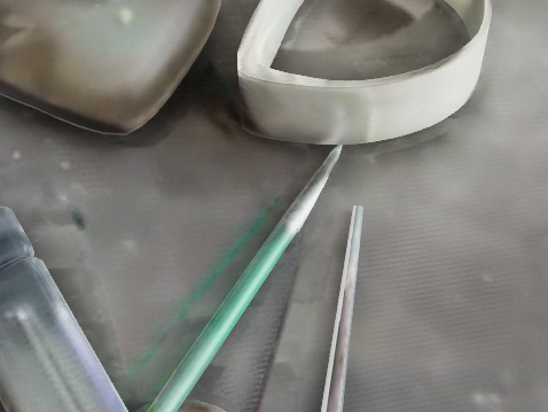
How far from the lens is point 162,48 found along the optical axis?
292 mm

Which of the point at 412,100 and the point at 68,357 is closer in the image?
the point at 68,357

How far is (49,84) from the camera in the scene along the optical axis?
0.289 meters

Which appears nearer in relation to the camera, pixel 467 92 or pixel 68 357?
pixel 68 357

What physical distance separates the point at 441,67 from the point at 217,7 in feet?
0.206

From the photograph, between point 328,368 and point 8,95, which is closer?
point 328,368

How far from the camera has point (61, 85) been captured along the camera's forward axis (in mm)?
288

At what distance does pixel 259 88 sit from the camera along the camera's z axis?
11.26 inches

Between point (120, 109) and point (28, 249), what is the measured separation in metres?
0.039

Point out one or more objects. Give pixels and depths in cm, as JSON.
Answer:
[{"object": "translucent grey container", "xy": [38, 347], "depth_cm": 26.5}, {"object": "long thin rod", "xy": [337, 386], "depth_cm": 26.9}, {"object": "thin green rod", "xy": [194, 370], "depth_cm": 26.0}]

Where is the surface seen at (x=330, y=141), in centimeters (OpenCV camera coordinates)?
(1.4, -1.6, 30.1)

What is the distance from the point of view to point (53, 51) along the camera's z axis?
28.7 centimetres

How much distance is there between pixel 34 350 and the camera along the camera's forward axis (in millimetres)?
265

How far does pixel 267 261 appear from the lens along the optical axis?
28.0 cm

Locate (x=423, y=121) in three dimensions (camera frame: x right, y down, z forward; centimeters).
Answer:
(3.7, -2.1, 30.1)

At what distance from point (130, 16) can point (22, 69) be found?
0.028 meters

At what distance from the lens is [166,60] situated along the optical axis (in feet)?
0.963
